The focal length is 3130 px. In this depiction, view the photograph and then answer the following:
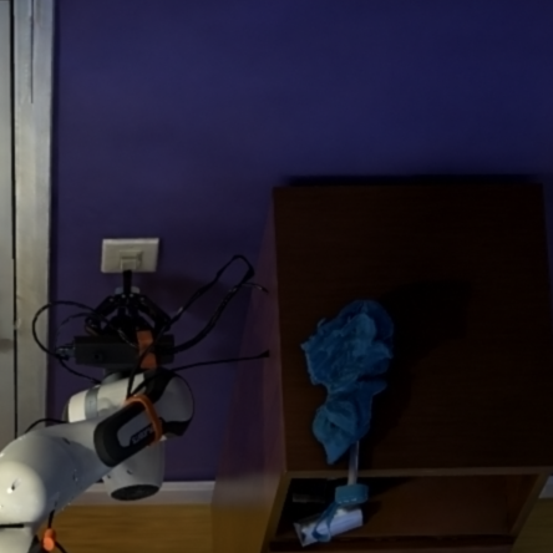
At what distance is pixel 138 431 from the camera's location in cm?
416.1

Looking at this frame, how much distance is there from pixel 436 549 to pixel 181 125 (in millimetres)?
798

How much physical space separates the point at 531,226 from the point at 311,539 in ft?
1.87

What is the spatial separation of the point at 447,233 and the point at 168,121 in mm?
431

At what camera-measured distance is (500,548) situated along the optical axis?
14.728 ft

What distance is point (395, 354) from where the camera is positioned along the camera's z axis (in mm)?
4160

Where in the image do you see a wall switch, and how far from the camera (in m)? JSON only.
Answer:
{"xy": [145, 255], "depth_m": 4.487}

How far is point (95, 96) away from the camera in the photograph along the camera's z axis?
3975mm

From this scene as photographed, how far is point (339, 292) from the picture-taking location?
4185 mm

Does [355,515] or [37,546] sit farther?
[355,515]

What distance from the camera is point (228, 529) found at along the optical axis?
5.16 meters

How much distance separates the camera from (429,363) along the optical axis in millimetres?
4159

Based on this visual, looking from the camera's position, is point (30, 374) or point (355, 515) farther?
point (30, 374)

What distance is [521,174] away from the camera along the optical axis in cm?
429.0

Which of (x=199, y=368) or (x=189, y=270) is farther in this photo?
(x=199, y=368)

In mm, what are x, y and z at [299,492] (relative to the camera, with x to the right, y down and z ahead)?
(33, 309, 4473)

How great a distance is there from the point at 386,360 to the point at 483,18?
534 millimetres

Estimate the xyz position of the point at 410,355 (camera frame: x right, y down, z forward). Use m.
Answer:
(0.178, 0.105, 4.161)

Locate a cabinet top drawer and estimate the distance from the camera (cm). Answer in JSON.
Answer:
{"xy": [473, 548], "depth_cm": 448.3}
